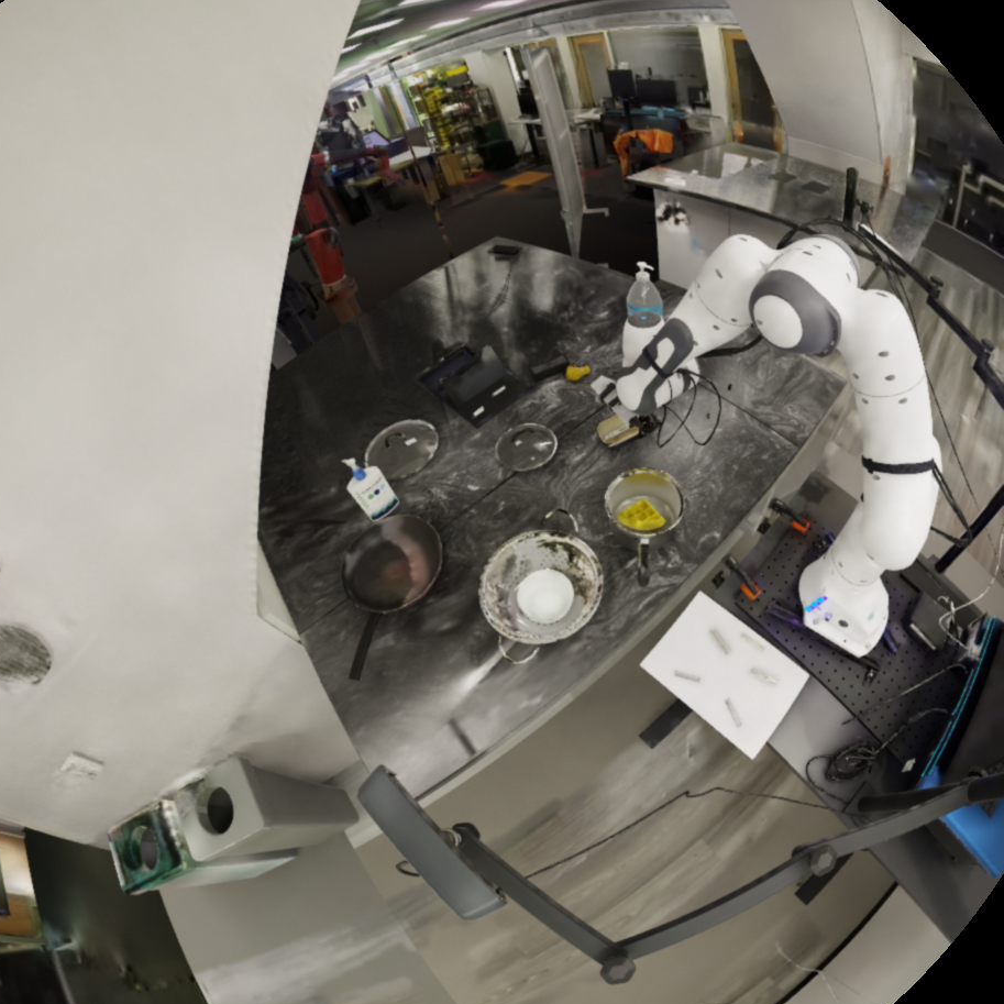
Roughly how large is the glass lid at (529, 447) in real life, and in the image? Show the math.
Real size: about 16.8 cm
Opposite edges: (495, 447), (556, 447)
Apparent size = 556 - 495 = 61 px
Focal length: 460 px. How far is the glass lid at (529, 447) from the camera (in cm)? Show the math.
Distance = focal length * real size / apparent size = 460 * 16.8 / 61 = 126.7 cm
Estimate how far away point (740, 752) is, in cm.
139.1
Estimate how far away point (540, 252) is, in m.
1.884
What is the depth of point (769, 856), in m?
1.095
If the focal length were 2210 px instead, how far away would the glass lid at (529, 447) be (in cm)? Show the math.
Distance = focal length * real size / apparent size = 2210 * 16.8 / 61 = 608.7 cm
